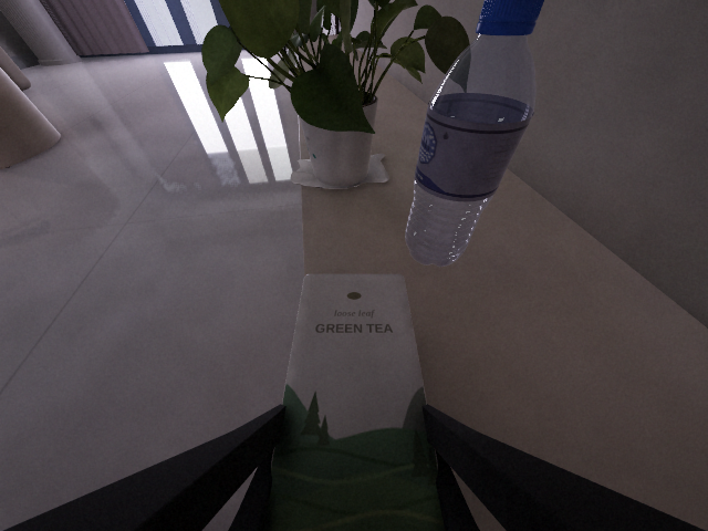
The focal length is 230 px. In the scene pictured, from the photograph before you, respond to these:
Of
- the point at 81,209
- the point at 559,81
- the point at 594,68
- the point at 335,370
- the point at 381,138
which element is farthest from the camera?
the point at 81,209

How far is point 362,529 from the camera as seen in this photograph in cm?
6.8

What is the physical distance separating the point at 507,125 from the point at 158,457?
608mm

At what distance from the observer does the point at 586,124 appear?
0.270m

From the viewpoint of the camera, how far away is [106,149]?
1159 mm

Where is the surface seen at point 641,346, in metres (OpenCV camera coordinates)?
(0.235, 0.067, 0.192)

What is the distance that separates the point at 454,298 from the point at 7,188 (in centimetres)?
167.0

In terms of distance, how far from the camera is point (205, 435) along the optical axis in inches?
15.43

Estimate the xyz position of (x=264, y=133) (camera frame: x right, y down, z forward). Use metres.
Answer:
(-0.482, -0.715, 1.266)

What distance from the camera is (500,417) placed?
16.2cm

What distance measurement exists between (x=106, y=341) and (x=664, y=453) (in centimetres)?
81.2

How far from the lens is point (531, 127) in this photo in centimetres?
33.8

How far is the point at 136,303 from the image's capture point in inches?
22.26

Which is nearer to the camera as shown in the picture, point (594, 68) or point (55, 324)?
point (594, 68)

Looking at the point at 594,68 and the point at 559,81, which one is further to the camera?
the point at 559,81

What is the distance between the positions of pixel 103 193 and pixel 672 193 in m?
1.439

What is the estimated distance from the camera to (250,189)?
0.894 m
